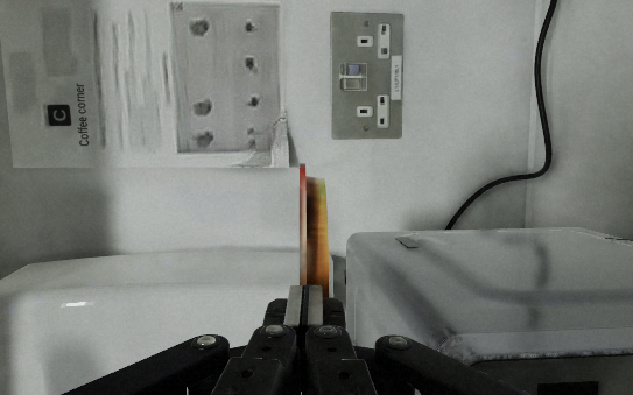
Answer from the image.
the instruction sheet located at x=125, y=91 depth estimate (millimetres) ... 568
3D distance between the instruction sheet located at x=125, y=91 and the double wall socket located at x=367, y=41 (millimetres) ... 285
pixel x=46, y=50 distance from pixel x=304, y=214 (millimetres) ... 503
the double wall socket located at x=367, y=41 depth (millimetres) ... 582
